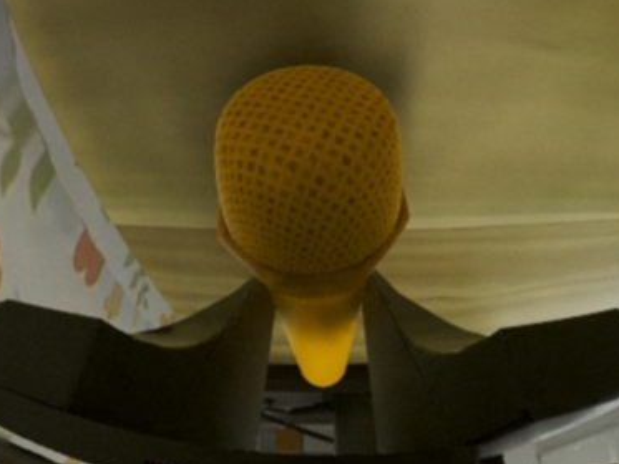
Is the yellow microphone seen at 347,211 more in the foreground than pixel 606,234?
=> Yes.
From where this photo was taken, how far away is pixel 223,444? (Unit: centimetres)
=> 8.0
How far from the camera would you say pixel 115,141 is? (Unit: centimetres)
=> 11.5
